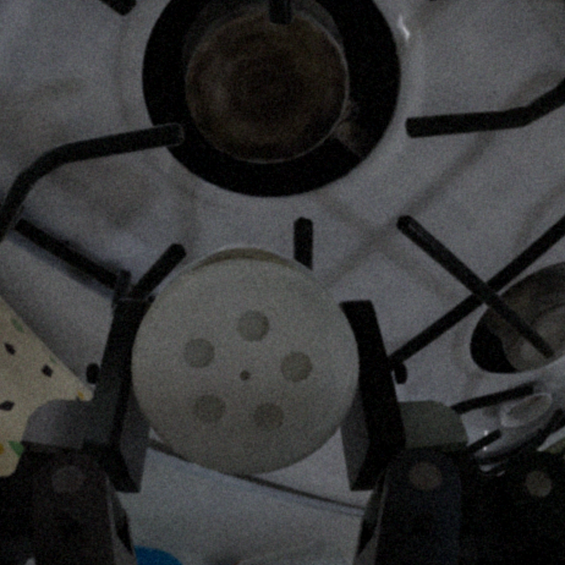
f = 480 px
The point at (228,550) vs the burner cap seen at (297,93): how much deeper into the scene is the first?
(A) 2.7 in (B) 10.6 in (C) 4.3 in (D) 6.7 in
(B)
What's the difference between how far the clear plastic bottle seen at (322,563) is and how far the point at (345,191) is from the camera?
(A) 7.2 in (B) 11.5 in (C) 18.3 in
(A)
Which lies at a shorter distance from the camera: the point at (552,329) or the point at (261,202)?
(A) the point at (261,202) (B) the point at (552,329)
(A)
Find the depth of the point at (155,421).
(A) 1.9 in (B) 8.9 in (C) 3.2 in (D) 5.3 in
(C)
